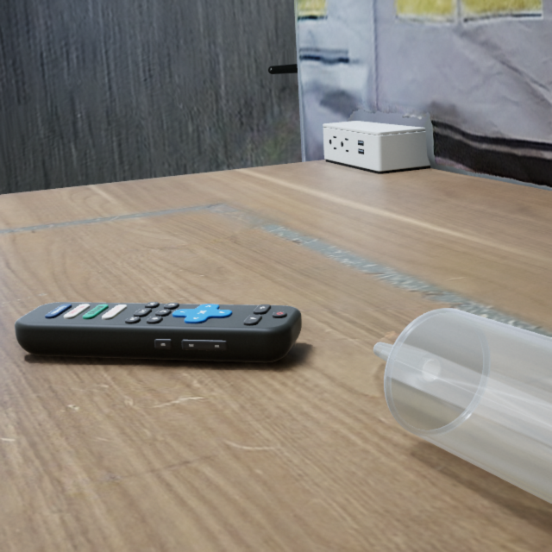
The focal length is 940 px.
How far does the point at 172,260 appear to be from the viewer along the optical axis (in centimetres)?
64.0

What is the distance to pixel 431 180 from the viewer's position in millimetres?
915

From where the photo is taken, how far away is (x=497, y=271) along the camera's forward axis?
1.852 ft

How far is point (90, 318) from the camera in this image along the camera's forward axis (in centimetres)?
44.4

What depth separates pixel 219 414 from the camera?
0.37 metres

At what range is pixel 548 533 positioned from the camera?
0.27 meters

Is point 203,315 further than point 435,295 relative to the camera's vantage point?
No

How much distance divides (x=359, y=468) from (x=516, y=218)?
43.9 cm

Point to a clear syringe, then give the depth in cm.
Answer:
(492, 369), 28.4 cm

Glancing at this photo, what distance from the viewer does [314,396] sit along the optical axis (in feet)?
1.26

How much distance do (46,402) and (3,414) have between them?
0.061 feet

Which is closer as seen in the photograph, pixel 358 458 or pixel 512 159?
pixel 358 458

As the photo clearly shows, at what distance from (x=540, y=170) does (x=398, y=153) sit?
0.583 ft

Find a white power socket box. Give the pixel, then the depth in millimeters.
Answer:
(398,147), 974 millimeters

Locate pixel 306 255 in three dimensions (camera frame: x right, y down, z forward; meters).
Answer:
(0.021, -0.014, 0.631)

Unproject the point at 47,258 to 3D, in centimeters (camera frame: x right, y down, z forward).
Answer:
(-16.1, -1.3, 66.6)

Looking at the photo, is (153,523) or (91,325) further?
(91,325)

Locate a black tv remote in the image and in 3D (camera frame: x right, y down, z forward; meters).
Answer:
(155,329), at (-0.054, 0.024, 0.426)

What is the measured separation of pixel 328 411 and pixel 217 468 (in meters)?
0.06

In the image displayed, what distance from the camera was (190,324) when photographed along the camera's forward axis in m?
0.43
